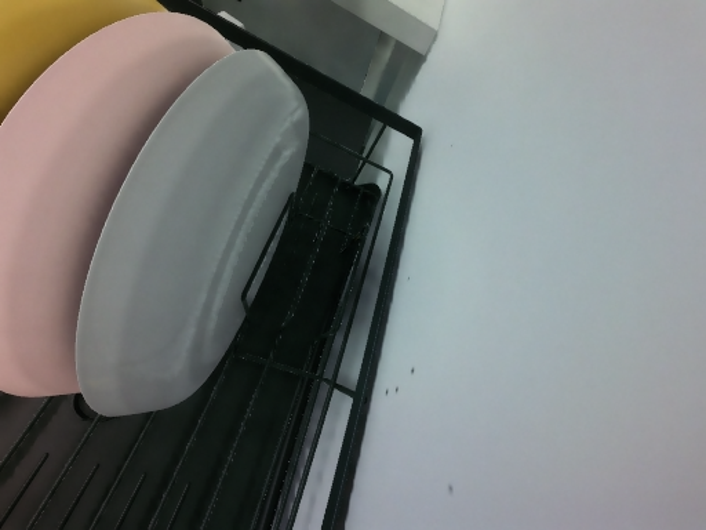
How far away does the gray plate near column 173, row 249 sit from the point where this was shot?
2.4 in.
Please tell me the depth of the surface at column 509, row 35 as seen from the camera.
4.9 in.
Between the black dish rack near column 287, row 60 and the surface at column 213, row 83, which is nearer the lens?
The surface at column 213, row 83.
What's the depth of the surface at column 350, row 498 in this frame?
4.1 in.
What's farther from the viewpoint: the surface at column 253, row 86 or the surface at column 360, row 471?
The surface at column 360, row 471.
